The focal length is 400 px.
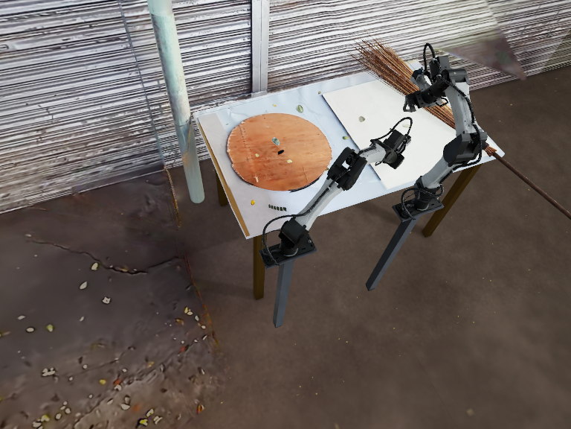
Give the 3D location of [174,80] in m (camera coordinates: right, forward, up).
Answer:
(-0.486, 1.740, 0.584)

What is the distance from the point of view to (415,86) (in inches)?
79.08

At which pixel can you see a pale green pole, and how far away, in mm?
[179,115], 1905 mm

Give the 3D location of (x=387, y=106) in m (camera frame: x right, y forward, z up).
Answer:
(0.523, 2.034, 0.549)

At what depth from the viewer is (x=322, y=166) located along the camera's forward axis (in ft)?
5.856

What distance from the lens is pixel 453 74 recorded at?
131.7cm

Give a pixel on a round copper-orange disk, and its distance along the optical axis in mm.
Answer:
[313, 150], 1837 mm

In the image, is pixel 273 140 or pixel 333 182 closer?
pixel 333 182

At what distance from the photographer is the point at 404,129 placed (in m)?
1.947

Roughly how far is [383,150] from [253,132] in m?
0.652

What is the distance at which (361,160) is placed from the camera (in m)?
1.372

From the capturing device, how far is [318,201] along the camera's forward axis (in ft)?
4.588

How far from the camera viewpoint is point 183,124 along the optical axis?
1.954 m

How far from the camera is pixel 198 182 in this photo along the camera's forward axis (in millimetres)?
2348

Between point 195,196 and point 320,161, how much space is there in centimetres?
97.0

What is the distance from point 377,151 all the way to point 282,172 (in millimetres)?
448

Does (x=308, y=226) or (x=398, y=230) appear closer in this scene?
(x=308, y=226)

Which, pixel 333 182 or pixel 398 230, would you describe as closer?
pixel 333 182

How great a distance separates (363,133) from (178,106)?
0.888 meters
